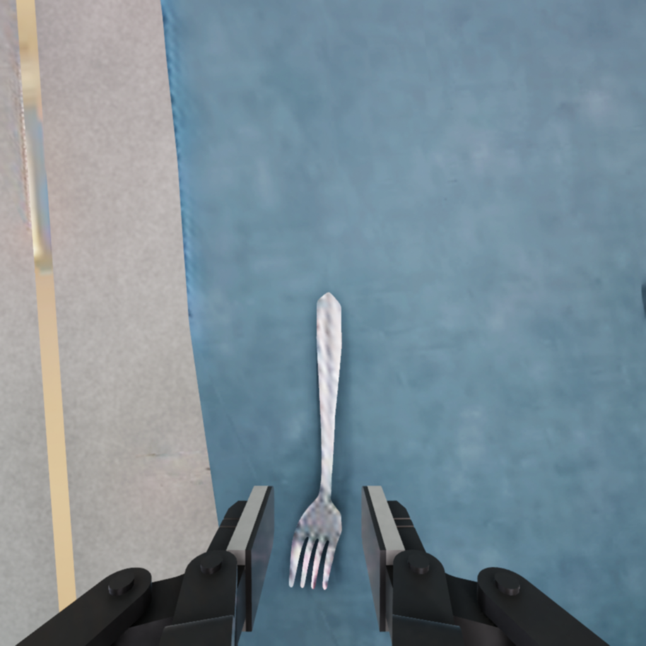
the silver fork seen at [324, 528] camera range - 21 centimeters
3D distance between the silver fork seen at [324, 528] and the spot at pixel [425, 609] - 15 centimeters
camera range to the spot at pixel [194, 600] - 7 centimeters
the spot at pixel [373, 552] vs the spot at pixel [537, 638] farther - the spot at pixel [373, 552]
lens-to-spot at pixel [79, 617] distance - 7 centimeters
d(the spot at pixel [293, 558], the spot at pixel [378, 501]) - 13 centimeters
the spot at pixel [425, 609] range from camera - 7 centimeters
the spot at pixel [194, 600] to the spot at pixel [537, 638] straight line - 7 centimeters
